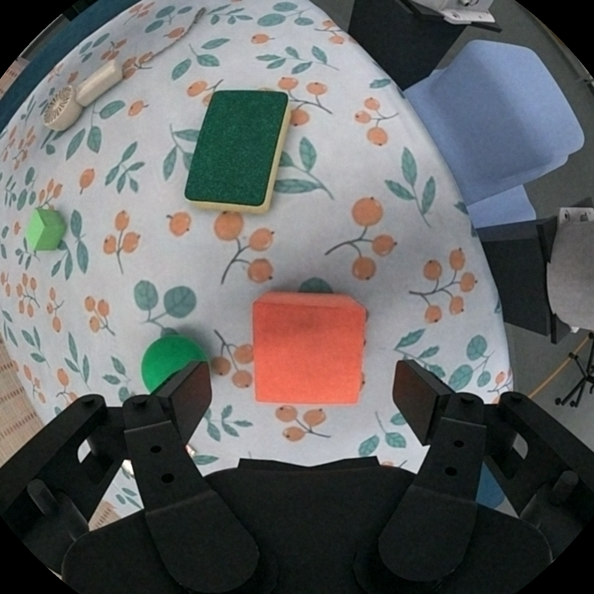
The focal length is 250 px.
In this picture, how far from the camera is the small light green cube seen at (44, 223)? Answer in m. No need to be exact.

0.17

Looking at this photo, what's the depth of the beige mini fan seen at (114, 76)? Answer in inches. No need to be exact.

7

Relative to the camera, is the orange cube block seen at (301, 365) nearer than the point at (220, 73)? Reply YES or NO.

YES.

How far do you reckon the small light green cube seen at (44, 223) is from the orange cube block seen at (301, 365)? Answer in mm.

309

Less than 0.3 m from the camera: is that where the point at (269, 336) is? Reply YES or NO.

YES.

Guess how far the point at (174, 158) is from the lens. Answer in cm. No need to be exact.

20

